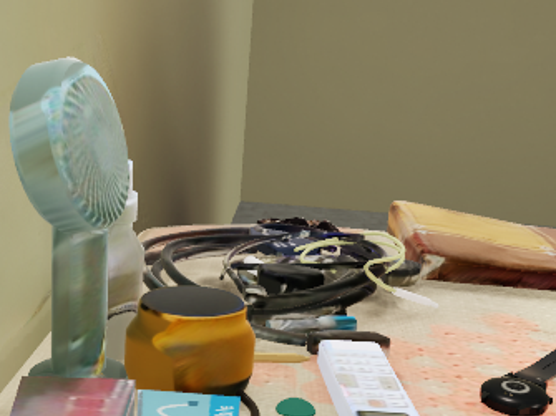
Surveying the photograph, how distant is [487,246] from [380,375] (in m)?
0.353

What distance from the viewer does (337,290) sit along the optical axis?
68.3cm

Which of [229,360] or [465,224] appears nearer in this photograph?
[229,360]

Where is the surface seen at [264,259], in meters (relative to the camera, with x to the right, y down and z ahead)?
(-0.013, 0.049, 0.819)

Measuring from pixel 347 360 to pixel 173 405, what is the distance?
139mm

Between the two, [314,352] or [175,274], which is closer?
[314,352]

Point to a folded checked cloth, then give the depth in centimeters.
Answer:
(513,266), 82.3 centimeters

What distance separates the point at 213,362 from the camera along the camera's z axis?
0.527 m

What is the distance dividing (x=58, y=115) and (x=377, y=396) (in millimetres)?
254

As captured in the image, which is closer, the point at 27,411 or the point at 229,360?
the point at 27,411

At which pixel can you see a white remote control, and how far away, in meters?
(360, 395), 0.530 meters

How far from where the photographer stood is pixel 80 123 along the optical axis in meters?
0.493

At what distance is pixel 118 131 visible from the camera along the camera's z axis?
0.553m

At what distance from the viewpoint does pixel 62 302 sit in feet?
1.721

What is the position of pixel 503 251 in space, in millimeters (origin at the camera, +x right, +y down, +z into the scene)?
(230, 44, 863)

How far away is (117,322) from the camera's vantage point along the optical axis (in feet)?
1.942

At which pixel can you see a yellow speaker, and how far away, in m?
[181, 358], 0.523 m

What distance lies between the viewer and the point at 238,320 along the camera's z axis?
0.543 m

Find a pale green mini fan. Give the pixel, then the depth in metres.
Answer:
(80,143), 0.489 metres

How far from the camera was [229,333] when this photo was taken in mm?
538

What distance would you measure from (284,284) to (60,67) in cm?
27.3
